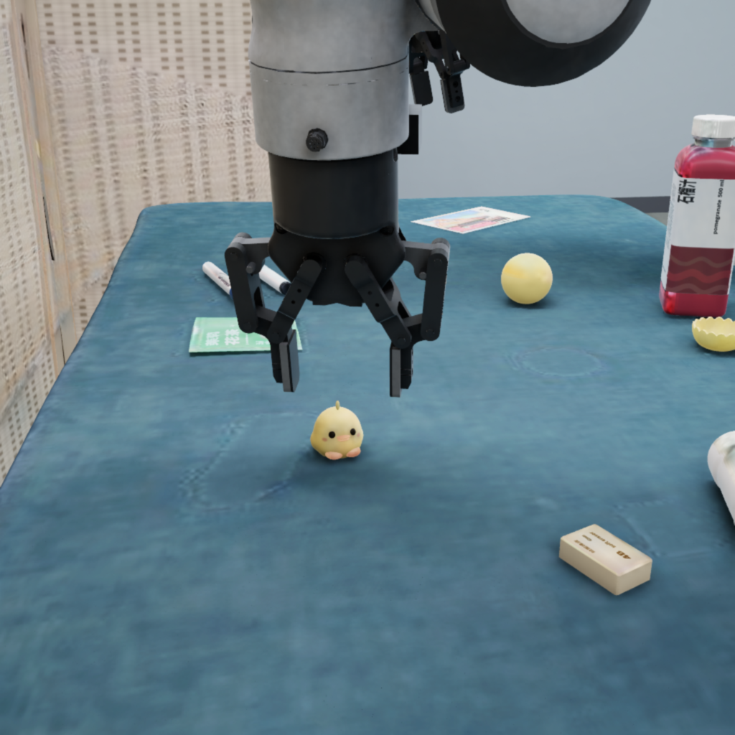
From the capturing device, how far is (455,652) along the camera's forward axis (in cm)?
44.2

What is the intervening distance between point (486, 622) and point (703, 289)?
529 millimetres

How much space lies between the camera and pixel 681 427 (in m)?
0.668

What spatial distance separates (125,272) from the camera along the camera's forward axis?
1046 mm

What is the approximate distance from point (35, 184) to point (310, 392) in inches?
34.12

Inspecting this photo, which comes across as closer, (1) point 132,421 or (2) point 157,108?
(1) point 132,421

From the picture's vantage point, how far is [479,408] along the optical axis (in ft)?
2.296

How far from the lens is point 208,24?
1.354 m

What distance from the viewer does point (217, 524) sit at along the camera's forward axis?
0.549 m

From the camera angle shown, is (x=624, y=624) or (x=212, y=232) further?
(x=212, y=232)

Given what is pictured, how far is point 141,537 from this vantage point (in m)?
0.537

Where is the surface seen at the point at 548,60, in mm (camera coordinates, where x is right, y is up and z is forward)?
(80, 136, 410)

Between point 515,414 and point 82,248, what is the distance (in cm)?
99.3

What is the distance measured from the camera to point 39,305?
1.452m

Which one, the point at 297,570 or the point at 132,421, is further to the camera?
the point at 132,421

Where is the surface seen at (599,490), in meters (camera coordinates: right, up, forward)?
(0.147, -0.078, 0.584)

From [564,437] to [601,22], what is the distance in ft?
1.068
